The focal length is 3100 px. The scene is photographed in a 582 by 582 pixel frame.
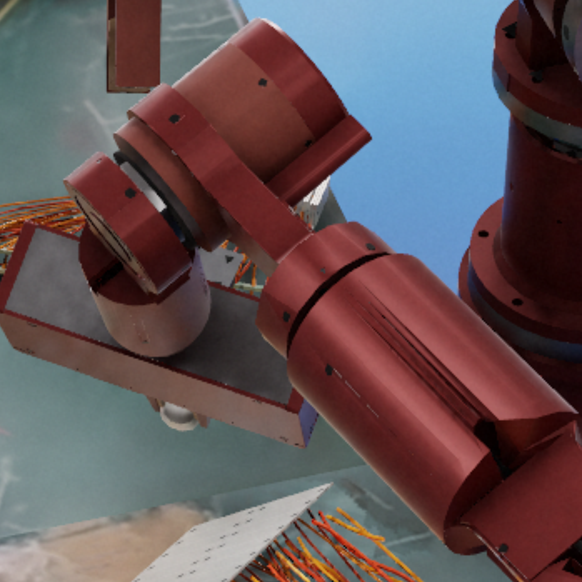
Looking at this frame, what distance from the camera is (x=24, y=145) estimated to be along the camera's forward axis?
187.4 cm

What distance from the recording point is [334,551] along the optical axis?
162.2 centimetres

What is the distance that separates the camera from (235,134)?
1.173 metres

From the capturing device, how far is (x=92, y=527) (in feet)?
5.353

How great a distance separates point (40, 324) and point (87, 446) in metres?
0.353

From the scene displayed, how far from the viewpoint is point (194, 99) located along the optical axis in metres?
1.179

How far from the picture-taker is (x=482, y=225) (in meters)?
1.784

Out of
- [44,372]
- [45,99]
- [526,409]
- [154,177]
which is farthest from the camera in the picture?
[45,99]

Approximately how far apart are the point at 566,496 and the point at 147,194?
0.673ft

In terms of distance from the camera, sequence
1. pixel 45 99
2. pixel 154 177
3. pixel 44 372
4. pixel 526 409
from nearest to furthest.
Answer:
pixel 526 409 → pixel 154 177 → pixel 44 372 → pixel 45 99

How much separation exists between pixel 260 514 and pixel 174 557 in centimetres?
4.9

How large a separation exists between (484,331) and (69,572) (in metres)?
0.544

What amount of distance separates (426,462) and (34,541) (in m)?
0.573

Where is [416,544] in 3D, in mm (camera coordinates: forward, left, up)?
(1627, -65, -133)

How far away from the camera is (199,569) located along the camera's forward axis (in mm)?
1525

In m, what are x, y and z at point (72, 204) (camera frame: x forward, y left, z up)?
(1.799, 0.127, 0.050)

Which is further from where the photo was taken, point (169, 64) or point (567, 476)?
point (169, 64)

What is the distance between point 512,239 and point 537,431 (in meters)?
0.656

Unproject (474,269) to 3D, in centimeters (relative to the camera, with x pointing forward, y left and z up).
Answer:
(175.5, -10.4, 1.2)

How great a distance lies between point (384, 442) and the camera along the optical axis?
3.603ft

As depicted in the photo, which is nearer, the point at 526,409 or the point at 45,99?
the point at 526,409

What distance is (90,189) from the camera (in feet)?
3.845

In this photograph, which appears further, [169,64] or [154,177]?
[169,64]
